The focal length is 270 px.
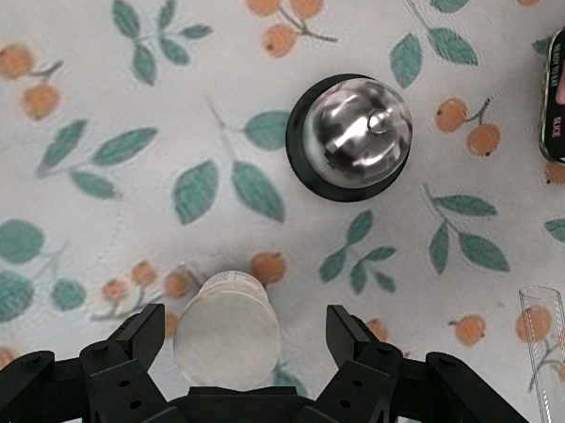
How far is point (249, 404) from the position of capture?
7.0 cm

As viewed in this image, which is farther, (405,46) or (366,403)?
(405,46)

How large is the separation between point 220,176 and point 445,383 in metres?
0.150

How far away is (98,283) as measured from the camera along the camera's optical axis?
0.560ft

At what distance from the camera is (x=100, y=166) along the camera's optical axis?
0.167 metres

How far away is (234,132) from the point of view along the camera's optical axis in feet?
0.582

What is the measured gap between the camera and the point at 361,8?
0.185 m

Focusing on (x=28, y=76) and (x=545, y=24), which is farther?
(x=545, y=24)

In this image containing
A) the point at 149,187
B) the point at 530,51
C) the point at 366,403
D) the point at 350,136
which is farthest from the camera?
the point at 530,51

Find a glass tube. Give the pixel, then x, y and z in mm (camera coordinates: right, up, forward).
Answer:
[548,323], at (175, -75, 195)

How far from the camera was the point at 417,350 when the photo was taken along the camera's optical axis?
0.202 metres

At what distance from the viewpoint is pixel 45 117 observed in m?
0.161

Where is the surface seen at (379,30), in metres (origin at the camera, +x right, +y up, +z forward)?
(0.063, 0.121, 0.188)

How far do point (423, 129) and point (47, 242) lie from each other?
266 mm

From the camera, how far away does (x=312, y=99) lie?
0.176 m

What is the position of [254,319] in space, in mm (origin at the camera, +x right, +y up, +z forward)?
(-15, -54, 133)

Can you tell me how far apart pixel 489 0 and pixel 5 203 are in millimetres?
350

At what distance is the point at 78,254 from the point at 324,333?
0.581ft
